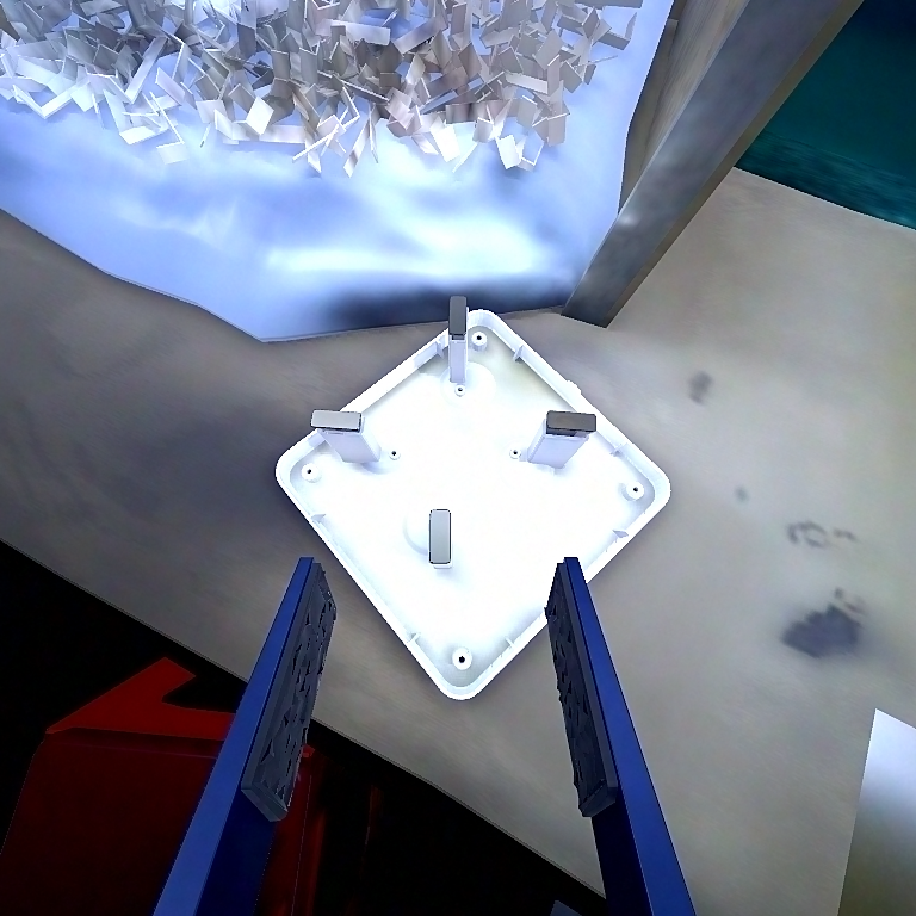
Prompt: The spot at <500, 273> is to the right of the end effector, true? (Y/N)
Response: Y

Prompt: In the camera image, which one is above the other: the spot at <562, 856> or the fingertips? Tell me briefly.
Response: The fingertips appear above the spot at <562, 856> in the camera image.

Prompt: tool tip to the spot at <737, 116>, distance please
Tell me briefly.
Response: 19.0 cm.

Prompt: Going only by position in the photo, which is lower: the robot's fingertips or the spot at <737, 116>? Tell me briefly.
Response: In the photo, the robot's fingertips appear lower than the spot at <737, 116>.

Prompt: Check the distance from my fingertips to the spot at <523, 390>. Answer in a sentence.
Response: I'd put it at 13.6 cm.

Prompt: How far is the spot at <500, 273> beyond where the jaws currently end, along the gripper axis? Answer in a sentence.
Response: I'd say 17.7 cm.

